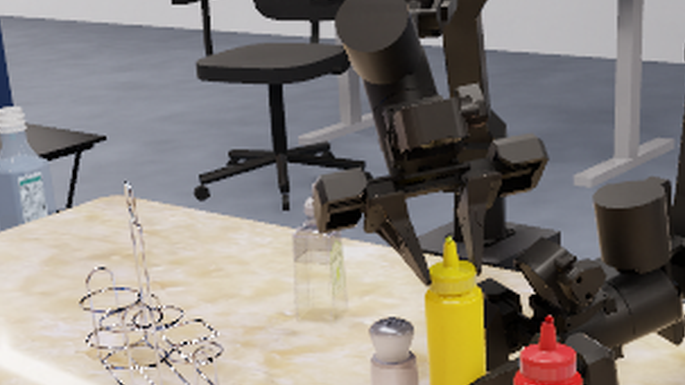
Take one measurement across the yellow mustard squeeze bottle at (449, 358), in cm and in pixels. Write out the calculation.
Physical span ≈ 4.7 cm
Edge pixels: (427, 359), (485, 357)
Apparent span = √((485 − 427)² + (359 − 357)²) = 58 px
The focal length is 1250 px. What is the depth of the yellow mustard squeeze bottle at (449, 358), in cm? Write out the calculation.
Depth = focal length × physical span / apparent span = 1250 × 4.7 / 58 = 101.3 cm
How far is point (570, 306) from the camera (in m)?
1.01
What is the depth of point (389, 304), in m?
1.34
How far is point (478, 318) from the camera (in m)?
0.99
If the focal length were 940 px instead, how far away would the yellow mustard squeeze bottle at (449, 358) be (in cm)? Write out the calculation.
Depth = focal length × physical span / apparent span = 940 × 4.7 / 58 = 76.2 cm
